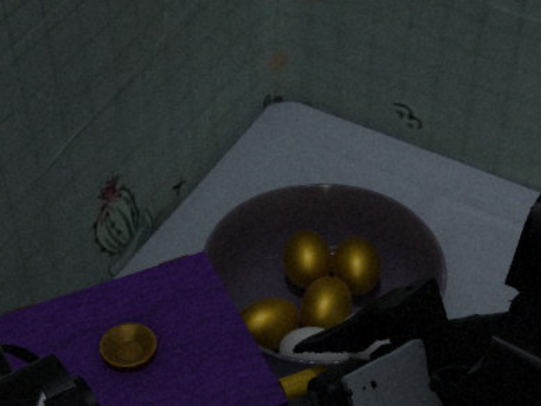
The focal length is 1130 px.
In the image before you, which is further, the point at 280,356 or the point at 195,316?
the point at 280,356

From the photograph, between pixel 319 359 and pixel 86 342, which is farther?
pixel 319 359

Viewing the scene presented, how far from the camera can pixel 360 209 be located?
1.03 m

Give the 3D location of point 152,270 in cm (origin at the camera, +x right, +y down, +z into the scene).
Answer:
(-8.8, 5.1, 84.4)

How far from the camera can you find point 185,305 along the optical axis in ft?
2.68

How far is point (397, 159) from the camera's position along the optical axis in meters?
1.16

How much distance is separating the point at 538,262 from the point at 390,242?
1.297 feet

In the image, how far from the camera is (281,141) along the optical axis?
1186 mm

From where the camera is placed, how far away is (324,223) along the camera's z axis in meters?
1.05

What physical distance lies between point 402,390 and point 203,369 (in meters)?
0.16

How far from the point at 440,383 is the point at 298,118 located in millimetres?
622

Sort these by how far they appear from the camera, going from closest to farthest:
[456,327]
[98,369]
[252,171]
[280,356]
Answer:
[456,327] → [98,369] → [280,356] → [252,171]

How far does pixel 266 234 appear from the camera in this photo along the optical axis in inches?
41.05

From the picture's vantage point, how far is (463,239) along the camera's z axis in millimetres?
1076

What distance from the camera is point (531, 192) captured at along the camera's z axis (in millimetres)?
1123

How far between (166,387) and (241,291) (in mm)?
266

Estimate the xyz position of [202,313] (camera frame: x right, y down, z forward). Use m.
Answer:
(-0.049, 0.080, 0.812)
